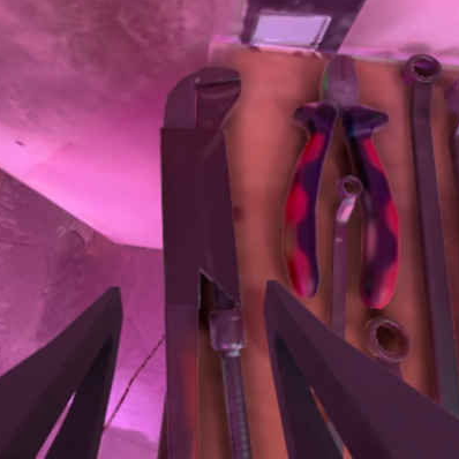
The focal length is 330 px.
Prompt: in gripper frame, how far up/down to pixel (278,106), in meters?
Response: up by 0.036 m

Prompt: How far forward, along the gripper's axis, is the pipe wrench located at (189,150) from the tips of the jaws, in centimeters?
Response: 8.9 cm

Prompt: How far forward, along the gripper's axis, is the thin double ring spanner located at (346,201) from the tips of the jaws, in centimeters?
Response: 7.2 cm

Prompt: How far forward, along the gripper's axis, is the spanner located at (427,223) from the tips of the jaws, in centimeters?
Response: 6.9 cm

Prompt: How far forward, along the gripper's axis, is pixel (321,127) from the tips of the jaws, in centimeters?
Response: 9.8 cm

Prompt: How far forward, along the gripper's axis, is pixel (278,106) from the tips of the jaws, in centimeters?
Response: 12.8 cm

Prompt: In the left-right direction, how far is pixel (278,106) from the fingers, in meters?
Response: right by 0.054 m

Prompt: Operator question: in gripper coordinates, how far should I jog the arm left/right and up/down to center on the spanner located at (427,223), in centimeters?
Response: right by 12.8 cm, then down by 1.5 cm

